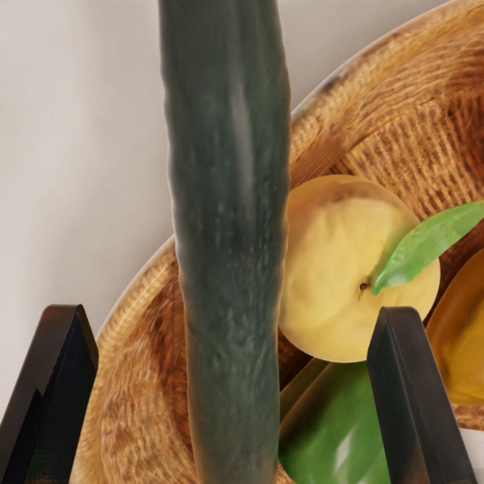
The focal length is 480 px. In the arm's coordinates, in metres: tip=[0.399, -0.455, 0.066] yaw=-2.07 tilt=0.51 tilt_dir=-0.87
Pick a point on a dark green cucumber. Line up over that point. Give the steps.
Dark green cucumber: pixel (242, 141)
Spot straight below the gripper: (216, 270)
Offset right in the image ≈ 0.006 m
Offset up in the image ≈ 0.036 m
Image right, in the arm's axes = (cos(yaw), sin(yaw)) = (cos(-2.07), sin(-2.07)) = (-0.479, -0.878)
Image up, in the arm's axes = (-sin(yaw), cos(yaw)) = (0.878, -0.479)
Move = offset right × image right + offset up × image up = 0.006 × (-0.479, -0.878) + 0.036 × (0.878, -0.479) = (0.029, -0.023) m
Target = tip + move = (0.399, -0.455) + (0.029, -0.023) = (0.428, -0.478) m
Distance to move = √(0.029² + (-0.023)²) = 0.037 m
Lined up already (within 0.02 m)? 0.037 ≥ 0.02, so no
